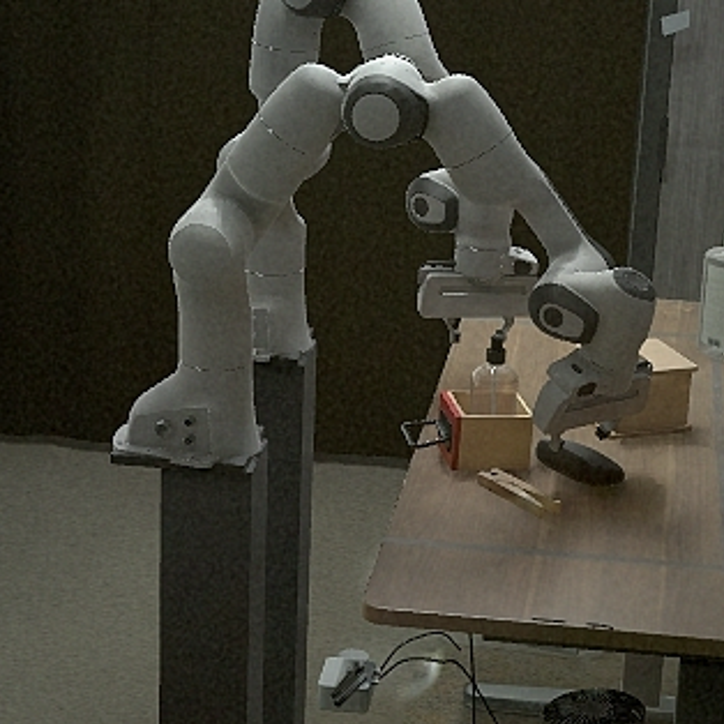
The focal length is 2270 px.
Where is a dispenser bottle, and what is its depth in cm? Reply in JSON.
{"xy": [485, 379], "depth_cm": 342.8}
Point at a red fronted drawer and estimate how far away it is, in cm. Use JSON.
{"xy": [466, 446], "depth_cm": 343.3}
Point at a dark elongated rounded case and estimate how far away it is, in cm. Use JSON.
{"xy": [589, 473], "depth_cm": 339.0}
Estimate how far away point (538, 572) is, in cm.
310.6
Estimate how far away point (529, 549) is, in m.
3.178
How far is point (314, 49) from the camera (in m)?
3.723
